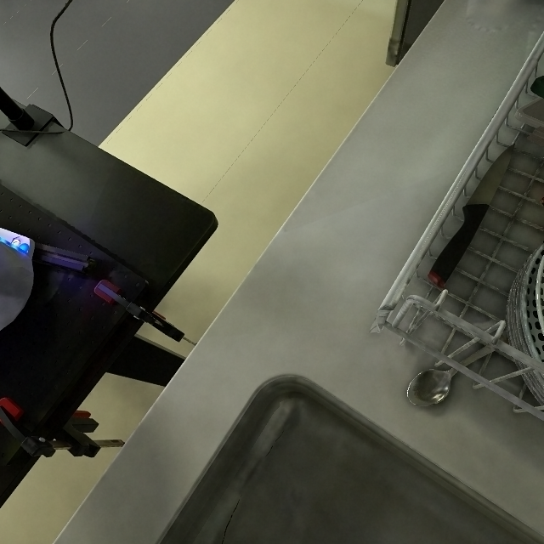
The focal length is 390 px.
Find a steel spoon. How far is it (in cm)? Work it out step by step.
Position in the image: (432, 380)
Opposite edges: (408, 388), (450, 386)
Apparent size = √((450 - 408)² + (388 - 386)²) = 42 px
Actual size ≈ 4.6 cm
Depth = focal length · actual size / apparent size = 390 · 4.6 / 42 = 42.7 cm
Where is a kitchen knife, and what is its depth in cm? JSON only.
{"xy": [484, 195], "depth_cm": 51.0}
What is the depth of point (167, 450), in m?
0.458
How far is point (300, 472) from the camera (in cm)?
55.0
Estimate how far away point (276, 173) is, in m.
1.624
